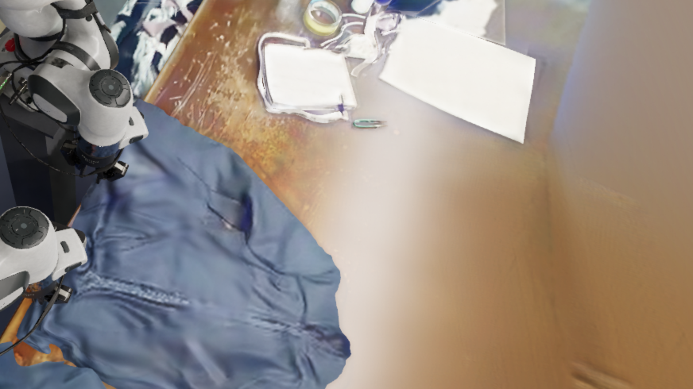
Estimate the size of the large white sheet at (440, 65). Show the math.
True span ≈ 41.6 cm
Endpoints: (390, 46), (529, 101)
Span in the image = √((529 − 390)² + (101 − 46)²) = 149 px
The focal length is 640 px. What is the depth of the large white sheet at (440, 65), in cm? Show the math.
Distance = focal length × true span / span in the image = 640 × 41.6 / 149 = 178.7 cm
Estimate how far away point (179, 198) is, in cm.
138.7
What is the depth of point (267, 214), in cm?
141.6
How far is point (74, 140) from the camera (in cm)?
115.6
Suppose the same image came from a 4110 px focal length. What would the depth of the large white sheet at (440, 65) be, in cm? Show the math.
Distance = focal length × true span / span in the image = 4110 × 41.6 / 149 = 1147.5 cm
